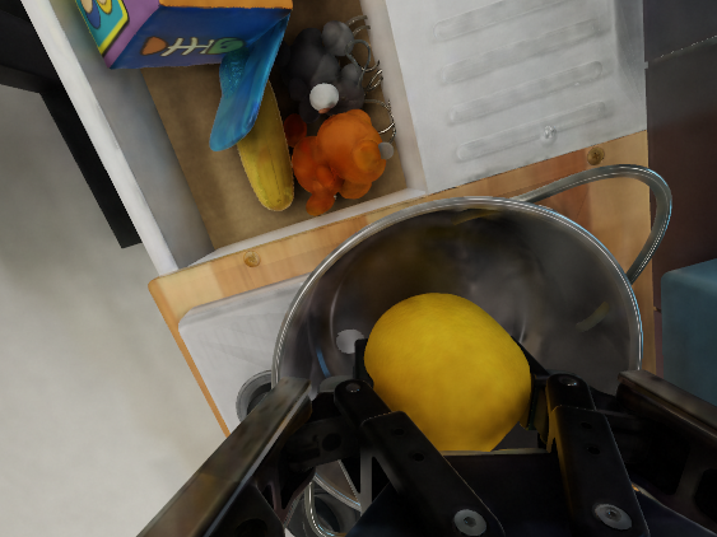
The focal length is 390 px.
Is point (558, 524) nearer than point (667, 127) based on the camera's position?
Yes

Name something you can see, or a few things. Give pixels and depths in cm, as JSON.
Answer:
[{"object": "orange plush toy", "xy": [354, 163], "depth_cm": 25.0}, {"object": "grey plush toy", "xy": [313, 64], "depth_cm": 26.1}]

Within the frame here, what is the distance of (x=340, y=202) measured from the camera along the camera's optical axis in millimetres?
302

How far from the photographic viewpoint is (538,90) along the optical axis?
204mm

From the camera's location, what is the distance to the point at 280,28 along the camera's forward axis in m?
0.23

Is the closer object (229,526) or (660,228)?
(229,526)

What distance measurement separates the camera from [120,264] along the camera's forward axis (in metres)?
0.81

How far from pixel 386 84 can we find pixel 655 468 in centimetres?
25.9

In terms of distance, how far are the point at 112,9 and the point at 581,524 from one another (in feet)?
0.88

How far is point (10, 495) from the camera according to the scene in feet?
3.04

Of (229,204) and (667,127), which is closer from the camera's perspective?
(667,127)

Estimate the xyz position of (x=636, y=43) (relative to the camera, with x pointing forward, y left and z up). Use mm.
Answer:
(197, -136, 104)

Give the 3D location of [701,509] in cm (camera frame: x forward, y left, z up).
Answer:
(8.6, -8.7, -6.2)

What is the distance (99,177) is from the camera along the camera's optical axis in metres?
0.73

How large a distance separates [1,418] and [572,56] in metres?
1.23

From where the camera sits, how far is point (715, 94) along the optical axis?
163mm

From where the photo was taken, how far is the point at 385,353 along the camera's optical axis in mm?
121

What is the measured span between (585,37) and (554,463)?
20.3cm
